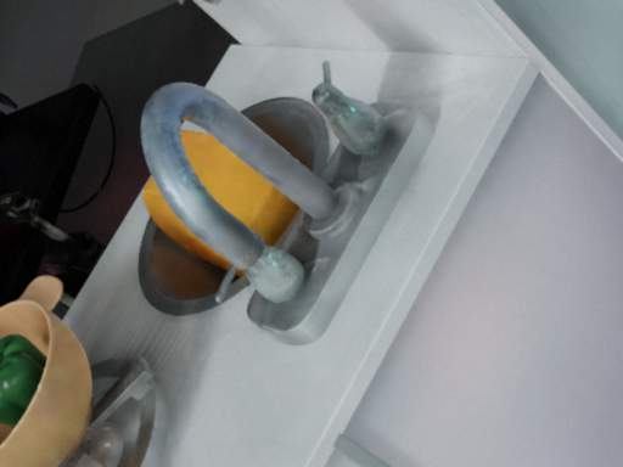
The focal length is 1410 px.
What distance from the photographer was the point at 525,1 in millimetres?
788

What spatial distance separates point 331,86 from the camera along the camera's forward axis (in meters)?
0.788

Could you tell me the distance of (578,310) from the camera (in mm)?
848

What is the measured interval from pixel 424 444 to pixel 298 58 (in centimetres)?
29.7

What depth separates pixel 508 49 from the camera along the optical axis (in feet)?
2.604

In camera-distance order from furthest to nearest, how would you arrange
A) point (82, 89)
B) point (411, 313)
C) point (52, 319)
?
1. point (82, 89)
2. point (52, 319)
3. point (411, 313)

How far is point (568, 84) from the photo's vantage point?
0.813m

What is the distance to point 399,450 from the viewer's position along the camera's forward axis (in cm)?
77.5

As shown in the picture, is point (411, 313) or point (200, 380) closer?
point (411, 313)

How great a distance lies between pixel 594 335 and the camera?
86.0 cm

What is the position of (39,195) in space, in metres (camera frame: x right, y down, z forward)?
(-0.271, -0.038, 1.402)

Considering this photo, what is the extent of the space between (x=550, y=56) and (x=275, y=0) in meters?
0.195

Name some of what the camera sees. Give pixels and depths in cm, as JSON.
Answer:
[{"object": "tap spout", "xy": [299, 185], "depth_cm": 77.7}, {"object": "tap knob", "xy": [279, 271], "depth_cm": 77.3}]

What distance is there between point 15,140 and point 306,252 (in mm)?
780

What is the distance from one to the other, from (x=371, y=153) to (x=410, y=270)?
87mm

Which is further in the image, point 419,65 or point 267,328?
point 419,65

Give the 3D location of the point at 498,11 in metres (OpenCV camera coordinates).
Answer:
(0.102, -0.122, 0.771)

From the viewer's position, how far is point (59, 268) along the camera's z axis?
53.74 inches
